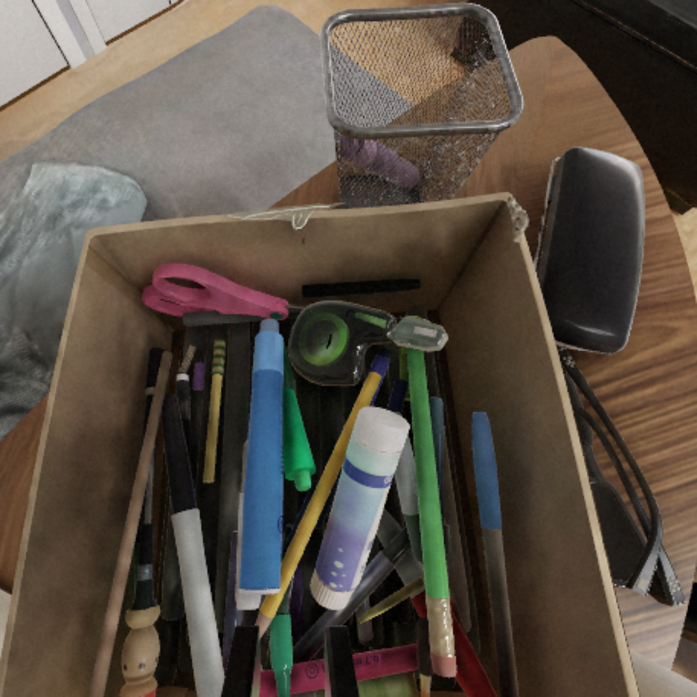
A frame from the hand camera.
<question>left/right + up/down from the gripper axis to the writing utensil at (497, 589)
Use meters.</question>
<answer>right: 0.086 m, down: 0.015 m</answer>
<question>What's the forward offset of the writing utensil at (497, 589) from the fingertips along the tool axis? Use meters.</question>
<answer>0.043 m</answer>
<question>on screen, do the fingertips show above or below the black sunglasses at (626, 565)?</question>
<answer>below</answer>
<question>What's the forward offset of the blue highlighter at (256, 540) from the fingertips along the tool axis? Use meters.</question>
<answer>0.042 m</answer>
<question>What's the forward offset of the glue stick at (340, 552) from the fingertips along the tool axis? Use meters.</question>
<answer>0.050 m</answer>
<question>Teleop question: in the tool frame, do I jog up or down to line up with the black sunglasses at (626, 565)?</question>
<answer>down</answer>
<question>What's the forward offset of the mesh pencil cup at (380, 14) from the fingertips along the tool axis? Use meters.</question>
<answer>0.140 m</answer>
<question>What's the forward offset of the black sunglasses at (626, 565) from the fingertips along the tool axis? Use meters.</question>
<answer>0.093 m</answer>
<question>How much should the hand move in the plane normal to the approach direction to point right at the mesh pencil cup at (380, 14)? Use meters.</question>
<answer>right: 0.049 m, up: 0.271 m</answer>
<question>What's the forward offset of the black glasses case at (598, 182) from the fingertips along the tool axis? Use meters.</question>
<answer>0.171 m</answer>
